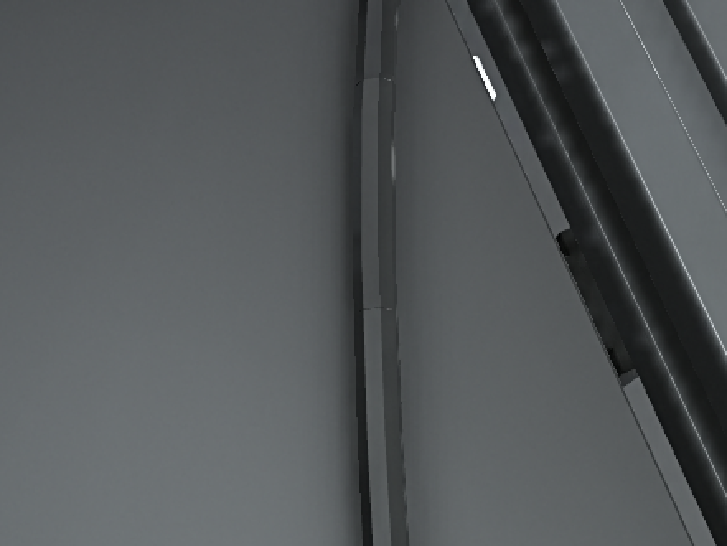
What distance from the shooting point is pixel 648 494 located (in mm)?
172

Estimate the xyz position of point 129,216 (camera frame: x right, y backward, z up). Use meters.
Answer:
(-0.035, -0.177, 0.008)

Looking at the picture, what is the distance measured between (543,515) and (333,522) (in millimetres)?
30

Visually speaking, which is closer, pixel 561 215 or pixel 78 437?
pixel 78 437

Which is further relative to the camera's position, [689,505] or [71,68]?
[689,505]

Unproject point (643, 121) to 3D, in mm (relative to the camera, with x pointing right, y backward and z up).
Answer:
(40, -164, 22)

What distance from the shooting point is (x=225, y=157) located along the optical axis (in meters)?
0.18

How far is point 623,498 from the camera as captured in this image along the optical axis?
171 mm

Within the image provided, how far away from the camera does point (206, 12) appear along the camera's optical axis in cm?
18.9

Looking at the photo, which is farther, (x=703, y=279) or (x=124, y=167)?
(x=124, y=167)

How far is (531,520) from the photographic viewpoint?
16.9 cm

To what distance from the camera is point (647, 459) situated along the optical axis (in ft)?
0.57

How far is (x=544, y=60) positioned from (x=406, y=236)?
38 millimetres

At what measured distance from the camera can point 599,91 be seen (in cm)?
16.5

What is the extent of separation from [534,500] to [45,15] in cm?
10.6

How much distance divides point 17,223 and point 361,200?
51 millimetres

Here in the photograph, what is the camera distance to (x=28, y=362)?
0.17 m
